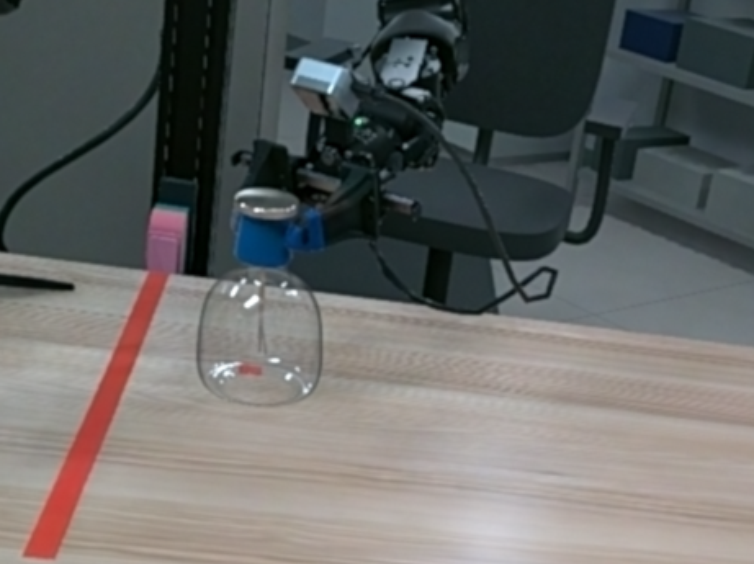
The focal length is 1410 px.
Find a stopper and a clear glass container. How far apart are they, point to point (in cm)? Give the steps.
Stopper: at (273, 208), depth ≈ 102.1 cm
Clear glass container: at (262, 308), depth ≈ 104.0 cm
Difference across the image ≈ 7.1 cm
Depth difference = 104.0 − 102.1 = 1.9 cm
Straight-line distance = √(difference across the image² + depth difference²) = √(7.1² + 1.9²) = 7.3 cm
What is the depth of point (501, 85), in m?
2.92
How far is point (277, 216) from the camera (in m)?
1.02
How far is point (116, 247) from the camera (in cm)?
194.8
